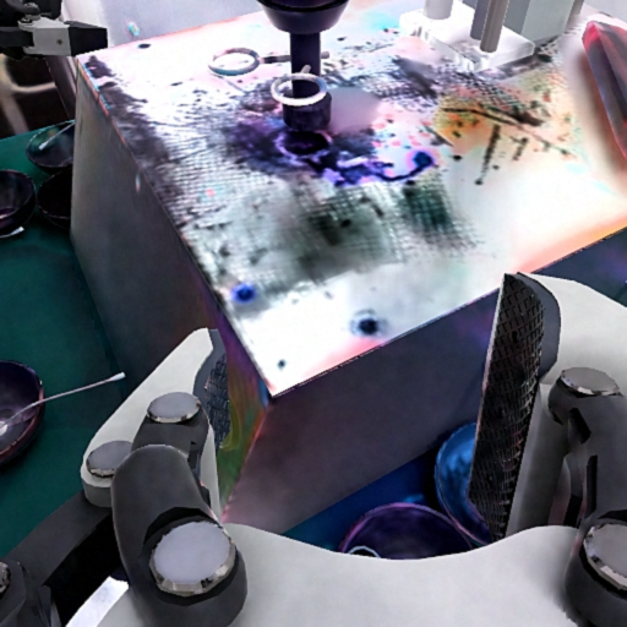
Prompt: Is it the dark hollow half ball near (27, 420) or the black machine fixture near (315, 109) that's farther from the camera?
Response: the dark hollow half ball

Prompt: Is it the surface at (11, 519) or the surface at (191, 227) that's farther from the camera?
Response: the surface at (11, 519)

Prompt: Is it the surface at (306, 416) or the surface at (1, 38) that's farther from the camera?
Response: the surface at (1, 38)

